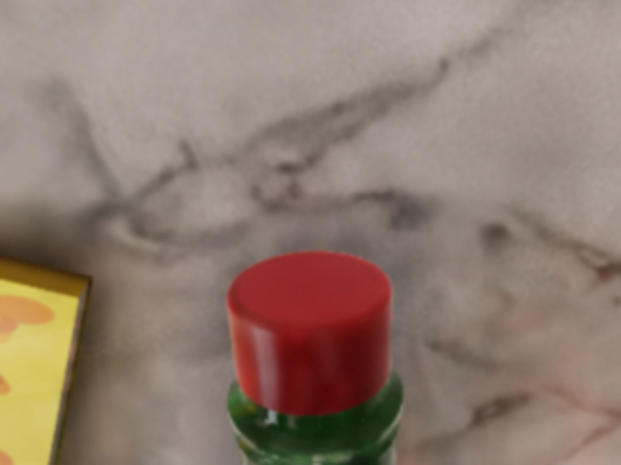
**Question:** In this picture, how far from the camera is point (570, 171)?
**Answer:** 3.9 in from the camera.

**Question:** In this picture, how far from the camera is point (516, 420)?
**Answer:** 4.8 in from the camera.

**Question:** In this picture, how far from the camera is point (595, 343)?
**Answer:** 4.5 in from the camera.

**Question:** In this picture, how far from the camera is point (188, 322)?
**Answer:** 4.3 in from the camera.

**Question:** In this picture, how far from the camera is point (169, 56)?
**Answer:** 3.5 in from the camera.

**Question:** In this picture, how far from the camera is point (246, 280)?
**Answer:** 3.2 in from the camera.

